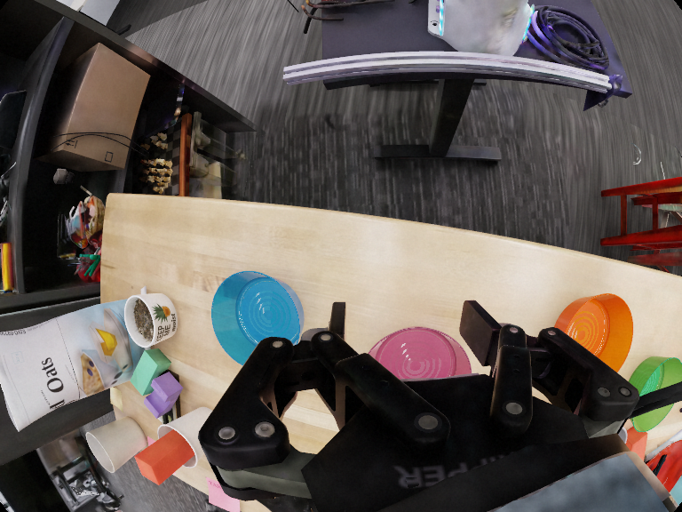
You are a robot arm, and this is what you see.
<question>Not the pixel distance, the real one: how far is the cardboard carton at x=103, y=74 from the red block at x=173, y=449? Spell it out.</question>
<answer>ninety-five centimetres</answer>
<question>Not the pixel distance, the real one: how far is the purple block at x=164, y=404 from the white round container at x=166, y=325? Spell it out.</question>
<answer>fifteen centimetres</answer>
<question>Not the pixel distance, the real one: how far is the tall beige cup at x=118, y=437 from the stool at x=648, y=242? Spell it out.</question>
<answer>one hundred seventy-five centimetres</answer>
